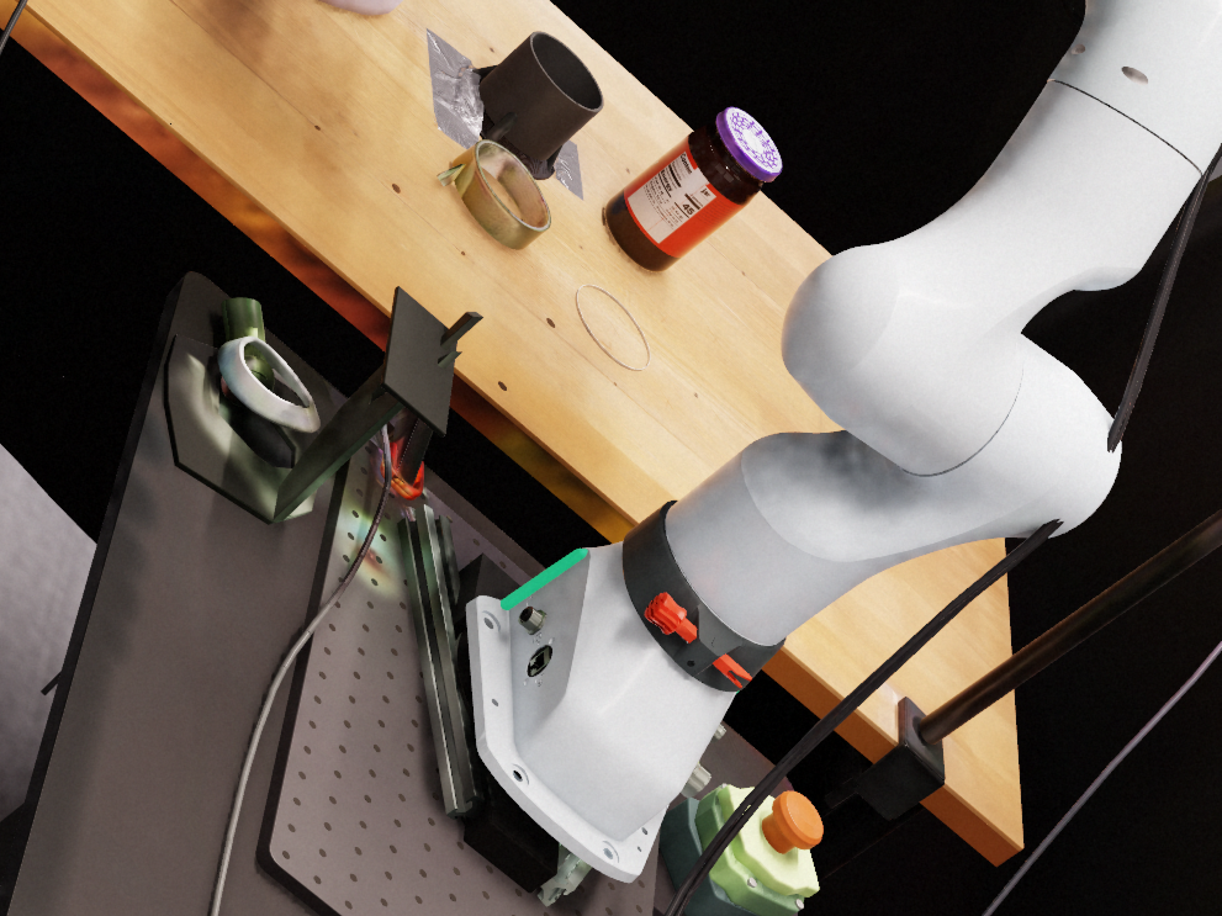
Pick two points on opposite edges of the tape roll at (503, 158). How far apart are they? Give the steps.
Actual size ≈ 8.4 cm
Edges: (462, 152), (540, 235)
Apparent size = √((540 - 462)² + (235 - 152)²) = 114 px
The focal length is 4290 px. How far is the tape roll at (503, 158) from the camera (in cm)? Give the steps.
Depth = focal length × actual size / apparent size = 4290 × 8.4 / 114 = 316.1 cm
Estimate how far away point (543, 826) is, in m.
2.655
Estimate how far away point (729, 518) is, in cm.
266.1
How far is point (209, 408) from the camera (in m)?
2.769
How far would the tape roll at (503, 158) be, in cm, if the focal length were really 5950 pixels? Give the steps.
Depth = focal length × actual size / apparent size = 5950 × 8.4 / 114 = 438.4 cm
